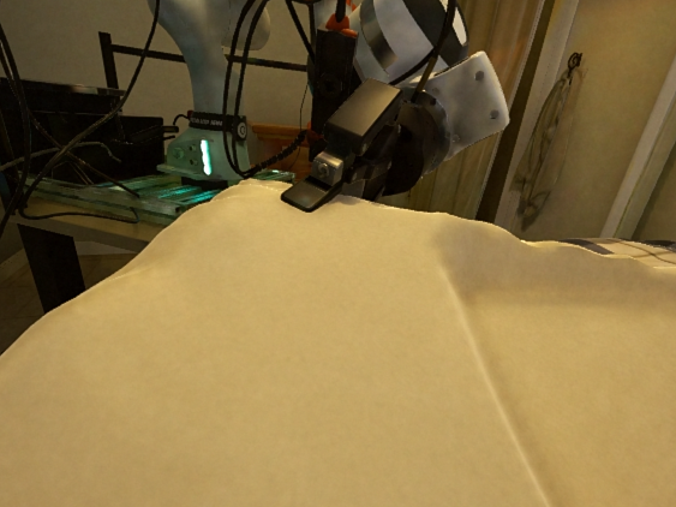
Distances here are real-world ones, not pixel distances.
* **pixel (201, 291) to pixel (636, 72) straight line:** 71.9 inches
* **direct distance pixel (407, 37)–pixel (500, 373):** 12.2 inches
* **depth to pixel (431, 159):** 11.3 inches
